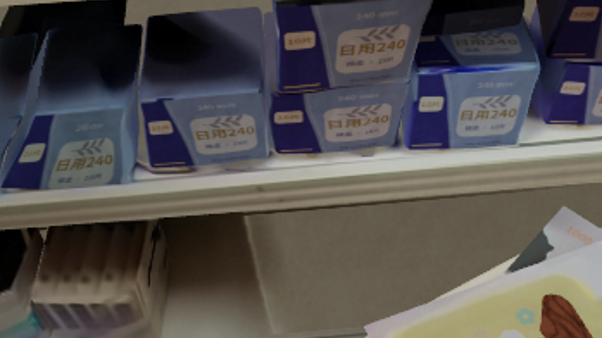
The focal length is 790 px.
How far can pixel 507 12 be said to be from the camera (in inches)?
29.74

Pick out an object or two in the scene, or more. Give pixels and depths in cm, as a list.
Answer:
- blue pad pack [192,107]: 74.3 cm

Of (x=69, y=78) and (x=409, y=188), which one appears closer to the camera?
(x=69, y=78)

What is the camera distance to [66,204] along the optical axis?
2.650ft

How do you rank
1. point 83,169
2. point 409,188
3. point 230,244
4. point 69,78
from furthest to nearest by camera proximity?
point 230,244, point 409,188, point 83,169, point 69,78

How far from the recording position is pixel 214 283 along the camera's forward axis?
47.99 inches

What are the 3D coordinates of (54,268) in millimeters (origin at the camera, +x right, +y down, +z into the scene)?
(-331, 133, 1040)

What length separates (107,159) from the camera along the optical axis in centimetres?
77.6

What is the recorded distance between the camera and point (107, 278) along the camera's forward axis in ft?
3.38

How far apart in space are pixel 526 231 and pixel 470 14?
24.54 inches

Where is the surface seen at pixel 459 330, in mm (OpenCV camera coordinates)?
(162, 165, 810)

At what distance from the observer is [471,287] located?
34.01 inches

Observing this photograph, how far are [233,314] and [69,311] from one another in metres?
0.26

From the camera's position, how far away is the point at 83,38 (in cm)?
76.2

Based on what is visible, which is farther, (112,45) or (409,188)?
(409,188)

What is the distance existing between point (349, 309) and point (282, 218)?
0.641 ft

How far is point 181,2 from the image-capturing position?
96.8 centimetres

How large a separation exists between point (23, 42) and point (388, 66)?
0.36m
